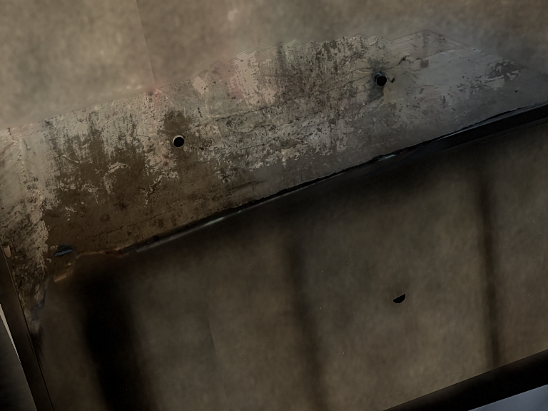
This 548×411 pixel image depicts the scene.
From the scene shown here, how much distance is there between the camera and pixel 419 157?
3326mm

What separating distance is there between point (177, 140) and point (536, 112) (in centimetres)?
101.0

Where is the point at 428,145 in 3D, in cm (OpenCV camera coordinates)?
(41.0, -15.8, 331.7)

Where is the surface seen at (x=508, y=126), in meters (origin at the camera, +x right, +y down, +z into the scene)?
(0.633, -0.213, 3.375)

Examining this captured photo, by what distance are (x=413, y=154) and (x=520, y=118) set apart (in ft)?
1.043

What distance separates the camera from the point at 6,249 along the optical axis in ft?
9.909

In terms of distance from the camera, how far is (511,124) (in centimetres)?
337.5

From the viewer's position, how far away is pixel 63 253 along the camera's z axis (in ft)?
10.112

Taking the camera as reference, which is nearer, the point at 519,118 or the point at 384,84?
the point at 384,84

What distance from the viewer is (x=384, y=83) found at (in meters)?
3.158

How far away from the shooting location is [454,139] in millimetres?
3336

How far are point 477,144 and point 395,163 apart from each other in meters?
0.239

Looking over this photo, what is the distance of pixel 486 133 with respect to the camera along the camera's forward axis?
3.361m

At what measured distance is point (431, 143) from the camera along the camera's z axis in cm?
331.7

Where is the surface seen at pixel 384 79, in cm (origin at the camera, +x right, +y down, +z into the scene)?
(28.0, -31.8, 315.2)

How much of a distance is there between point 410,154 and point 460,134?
0.148m

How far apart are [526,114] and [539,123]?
0.060 meters

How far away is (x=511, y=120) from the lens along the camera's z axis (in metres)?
3.367

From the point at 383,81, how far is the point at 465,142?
0.342 metres

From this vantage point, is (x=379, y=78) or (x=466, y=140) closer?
(x=379, y=78)
